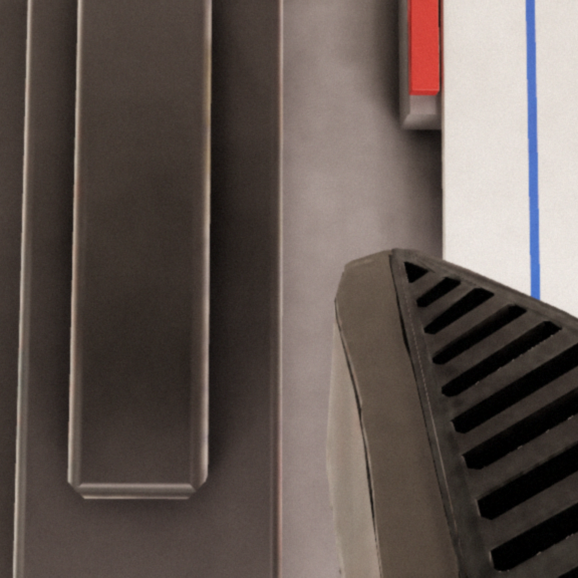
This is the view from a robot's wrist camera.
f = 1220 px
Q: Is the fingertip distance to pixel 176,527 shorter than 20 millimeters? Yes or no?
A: No.
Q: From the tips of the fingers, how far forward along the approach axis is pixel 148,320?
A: 1.5 centimeters.
